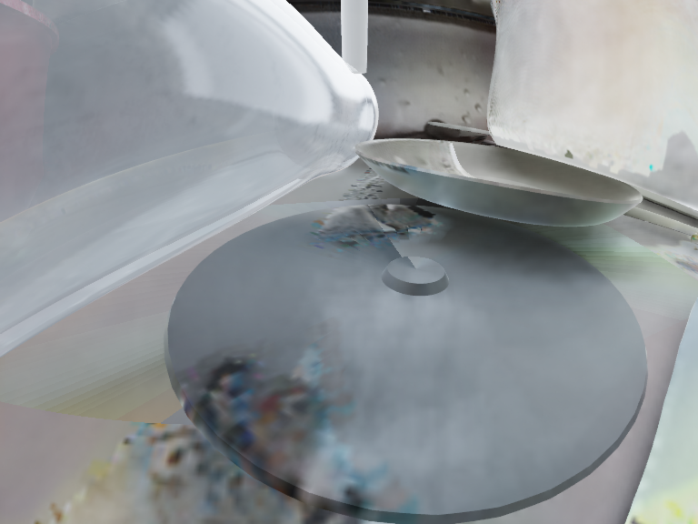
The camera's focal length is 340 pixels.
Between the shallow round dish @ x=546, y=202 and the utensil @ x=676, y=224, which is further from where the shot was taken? utensil
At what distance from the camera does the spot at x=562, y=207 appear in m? 0.06
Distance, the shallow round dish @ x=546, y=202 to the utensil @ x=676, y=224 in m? 0.08
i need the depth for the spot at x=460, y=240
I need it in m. 0.07
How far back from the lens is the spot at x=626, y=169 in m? 0.07
